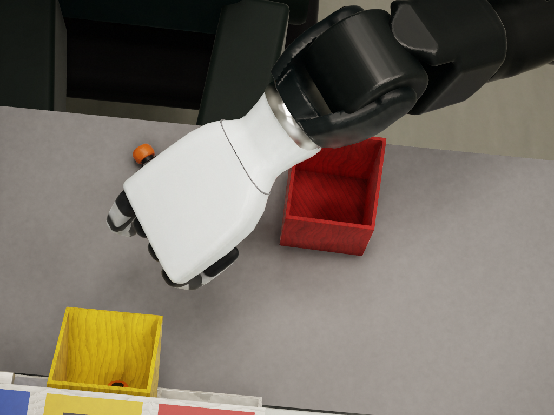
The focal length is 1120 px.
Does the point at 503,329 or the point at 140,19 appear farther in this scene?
the point at 140,19

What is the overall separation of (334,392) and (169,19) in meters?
0.52

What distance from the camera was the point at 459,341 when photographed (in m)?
0.94

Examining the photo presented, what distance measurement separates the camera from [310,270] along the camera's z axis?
37.64 inches

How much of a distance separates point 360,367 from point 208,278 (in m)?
0.18

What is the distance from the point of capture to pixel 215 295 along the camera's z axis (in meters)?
0.94

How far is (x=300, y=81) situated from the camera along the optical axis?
0.73 m

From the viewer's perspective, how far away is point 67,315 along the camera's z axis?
0.82 meters

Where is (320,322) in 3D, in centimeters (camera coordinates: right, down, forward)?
(3.7, 9.7, 94.1)

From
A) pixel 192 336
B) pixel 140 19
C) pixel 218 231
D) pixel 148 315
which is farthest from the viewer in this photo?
pixel 140 19

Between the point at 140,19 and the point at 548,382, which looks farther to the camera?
the point at 140,19

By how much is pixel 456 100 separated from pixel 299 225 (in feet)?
0.59

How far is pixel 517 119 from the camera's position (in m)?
1.84

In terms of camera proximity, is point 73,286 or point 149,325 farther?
point 73,286

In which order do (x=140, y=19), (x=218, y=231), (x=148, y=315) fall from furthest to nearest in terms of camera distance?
(x=140, y=19) → (x=148, y=315) → (x=218, y=231)

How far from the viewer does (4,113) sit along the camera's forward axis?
98.7 centimetres

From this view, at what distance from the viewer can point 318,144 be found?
2.421 feet

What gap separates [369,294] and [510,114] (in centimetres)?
96.9

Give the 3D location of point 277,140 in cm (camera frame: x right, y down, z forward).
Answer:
(0.0, -4.4, 74.0)

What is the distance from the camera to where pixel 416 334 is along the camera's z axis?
37.13 inches

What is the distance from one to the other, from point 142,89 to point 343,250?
18.65 inches

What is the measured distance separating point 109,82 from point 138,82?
0.04 metres

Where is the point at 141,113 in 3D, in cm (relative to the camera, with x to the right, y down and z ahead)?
(-21.8, -15.1, 180.1)
